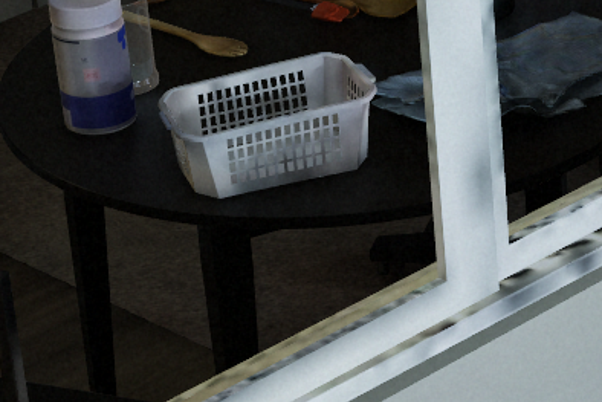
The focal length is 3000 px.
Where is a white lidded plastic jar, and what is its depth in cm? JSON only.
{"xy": [74, 29], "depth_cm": 443.6}
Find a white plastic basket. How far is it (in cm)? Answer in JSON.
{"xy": [252, 150], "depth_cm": 442.3}
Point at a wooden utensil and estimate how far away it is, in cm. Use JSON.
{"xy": [405, 3], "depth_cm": 486.1}
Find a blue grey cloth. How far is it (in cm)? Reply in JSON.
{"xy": [572, 55], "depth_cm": 461.0}
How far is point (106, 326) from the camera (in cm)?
506.6
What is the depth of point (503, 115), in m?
4.471
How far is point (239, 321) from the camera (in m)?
4.367
